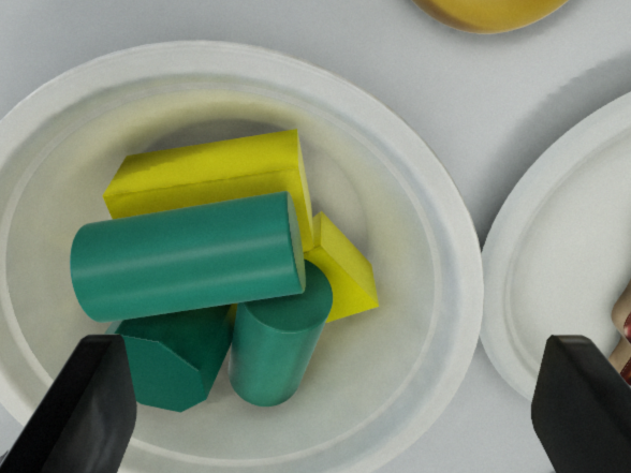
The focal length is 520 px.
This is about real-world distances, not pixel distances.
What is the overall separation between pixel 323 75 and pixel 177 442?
5.52 inches

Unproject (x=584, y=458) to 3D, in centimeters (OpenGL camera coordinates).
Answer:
(4.3, -3.5, -8.4)

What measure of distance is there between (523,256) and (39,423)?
0.590ft

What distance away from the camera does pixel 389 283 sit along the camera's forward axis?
0.191 m

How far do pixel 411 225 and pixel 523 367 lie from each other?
9.4cm

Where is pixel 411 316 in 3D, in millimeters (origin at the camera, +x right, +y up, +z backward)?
(32, -27, -176)

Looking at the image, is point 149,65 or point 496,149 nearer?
point 149,65

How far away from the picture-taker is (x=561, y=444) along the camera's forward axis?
0.091 m

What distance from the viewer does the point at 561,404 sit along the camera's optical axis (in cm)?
9.1

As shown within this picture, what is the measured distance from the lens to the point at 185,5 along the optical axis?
17.0 cm

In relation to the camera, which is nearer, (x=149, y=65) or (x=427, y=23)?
(x=149, y=65)

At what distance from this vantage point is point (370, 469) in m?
0.177

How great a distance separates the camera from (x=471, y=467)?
26.2 cm

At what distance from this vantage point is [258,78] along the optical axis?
12.3cm

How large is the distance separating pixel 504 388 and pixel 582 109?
0.417ft

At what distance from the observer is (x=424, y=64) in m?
0.179
